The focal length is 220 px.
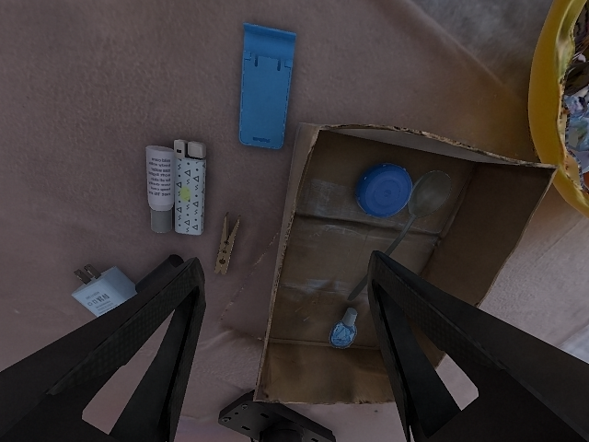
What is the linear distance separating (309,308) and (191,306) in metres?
0.198

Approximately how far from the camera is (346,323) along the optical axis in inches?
10.24

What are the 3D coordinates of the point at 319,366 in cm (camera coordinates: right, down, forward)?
(3.0, 17.5, 26.8)

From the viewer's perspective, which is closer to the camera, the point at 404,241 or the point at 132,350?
the point at 132,350

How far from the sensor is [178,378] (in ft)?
0.247

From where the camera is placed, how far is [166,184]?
18.2cm

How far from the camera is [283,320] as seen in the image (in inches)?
10.62

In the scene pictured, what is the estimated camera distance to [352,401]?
24.3 cm

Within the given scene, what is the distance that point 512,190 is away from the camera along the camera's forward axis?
6.94 inches

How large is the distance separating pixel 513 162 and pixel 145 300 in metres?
0.209

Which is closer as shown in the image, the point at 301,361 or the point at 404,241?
the point at 404,241

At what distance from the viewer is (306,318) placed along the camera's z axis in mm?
271

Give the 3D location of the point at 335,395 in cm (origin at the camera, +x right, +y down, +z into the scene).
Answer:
(4.5, 19.1, 24.5)

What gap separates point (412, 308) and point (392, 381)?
0.113ft

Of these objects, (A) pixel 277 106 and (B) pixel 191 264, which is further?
(A) pixel 277 106

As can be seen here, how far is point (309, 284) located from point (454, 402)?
184 millimetres

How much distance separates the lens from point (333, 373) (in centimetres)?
26.5

